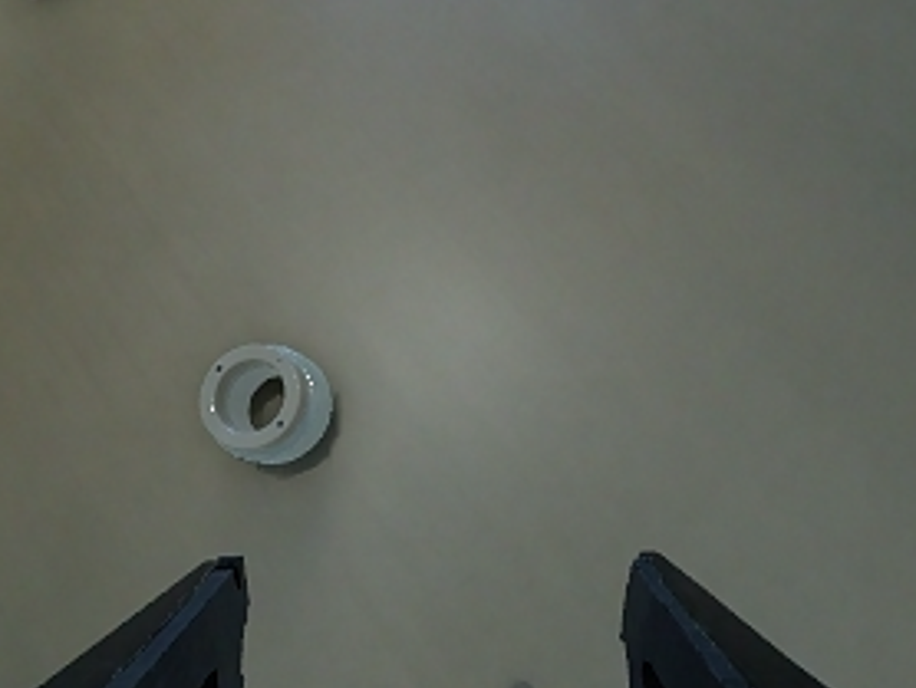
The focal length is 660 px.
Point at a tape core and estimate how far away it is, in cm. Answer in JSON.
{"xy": [298, 399], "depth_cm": 23.4}
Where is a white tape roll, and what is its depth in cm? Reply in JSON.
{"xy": [317, 399], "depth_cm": 24.4}
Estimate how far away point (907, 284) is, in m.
0.243
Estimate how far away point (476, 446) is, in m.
0.249
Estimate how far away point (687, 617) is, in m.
0.073
